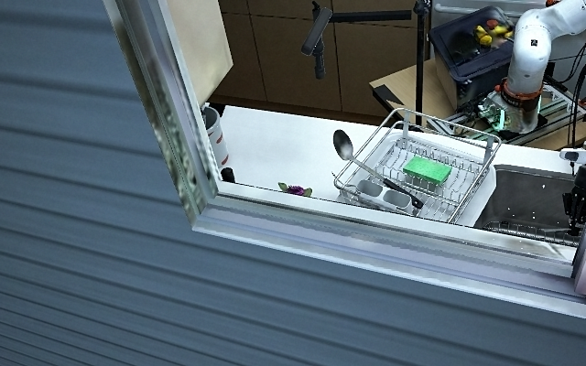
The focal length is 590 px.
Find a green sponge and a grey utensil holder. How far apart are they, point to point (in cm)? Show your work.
Green sponge: at (432, 175), depth ≈ 167.5 cm
Grey utensil holder: at (389, 203), depth ≈ 152.7 cm
Gap in the image plane ≈ 16.4 cm
Depth gap = 167.5 − 152.7 = 14.8 cm
Total distance = √(gap in the image plane² + depth gap²) = √(16.4² + 14.8²) = 22.1 cm
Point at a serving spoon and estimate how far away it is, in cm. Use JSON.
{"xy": [346, 144], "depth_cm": 166.7}
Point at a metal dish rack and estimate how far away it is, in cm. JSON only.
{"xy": [490, 146], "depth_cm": 168.4}
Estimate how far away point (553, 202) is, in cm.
177.6
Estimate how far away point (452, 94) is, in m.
2.217
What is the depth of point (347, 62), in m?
3.042
